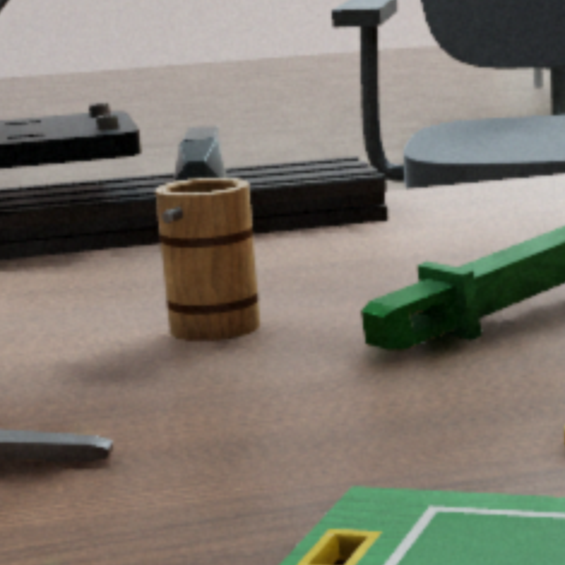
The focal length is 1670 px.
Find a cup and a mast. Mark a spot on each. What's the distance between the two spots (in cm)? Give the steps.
Cup: pixel (205, 280), depth ≈ 53.3 cm
Mast: pixel (431, 306), depth ≈ 51.6 cm
Offset across the image ≈ 7.3 cm
Depth offset = 53.3 − 51.6 = 1.7 cm
Straight-line distance = √(offset across the image² + depth offset²) = √(7.3² + 1.7²) = 7.5 cm
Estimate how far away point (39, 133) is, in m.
0.687
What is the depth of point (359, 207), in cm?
71.1
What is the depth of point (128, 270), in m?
0.646
